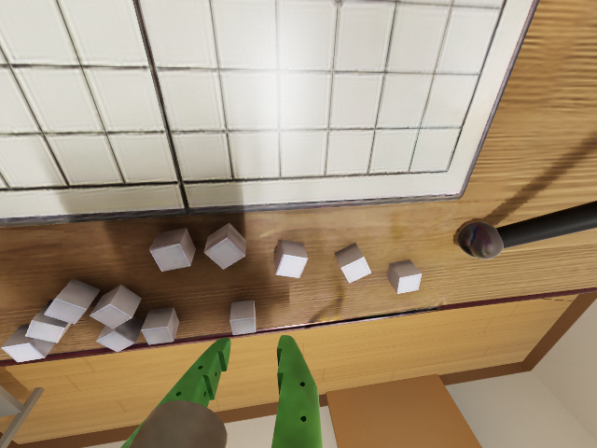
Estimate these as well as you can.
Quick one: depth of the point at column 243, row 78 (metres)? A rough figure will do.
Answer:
0.06 metres
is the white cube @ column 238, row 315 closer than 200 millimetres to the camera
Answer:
Yes
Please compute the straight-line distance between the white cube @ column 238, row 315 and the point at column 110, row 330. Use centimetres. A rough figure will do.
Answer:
5 centimetres
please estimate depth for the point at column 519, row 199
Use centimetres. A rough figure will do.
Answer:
12 centimetres
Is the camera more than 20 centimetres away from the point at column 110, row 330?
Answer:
No
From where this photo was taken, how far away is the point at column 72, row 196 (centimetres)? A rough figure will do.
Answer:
7 centimetres
